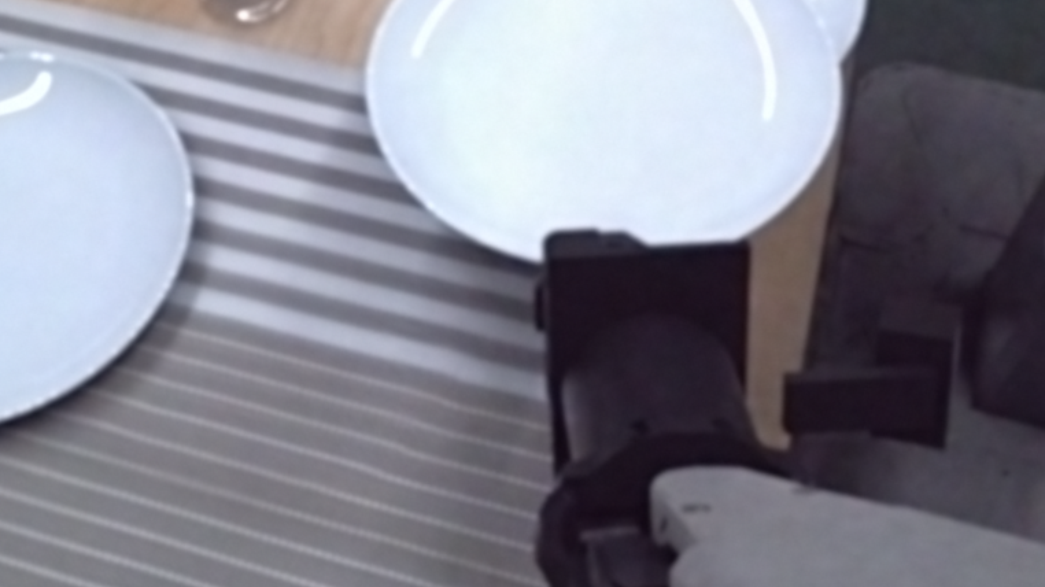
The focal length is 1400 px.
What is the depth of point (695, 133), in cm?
59.0
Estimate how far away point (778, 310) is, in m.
0.628
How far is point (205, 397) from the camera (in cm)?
61.2
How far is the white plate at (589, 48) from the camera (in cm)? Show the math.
Physical size ≈ 20.2 cm
Edges: (367, 106), (834, 50)
Apparent size = √((834 - 367)² + (106 - 50)²) = 470 px
Distance = focal length × physical size / apparent size = 1400 × 20.2 / 470 = 60.2 cm
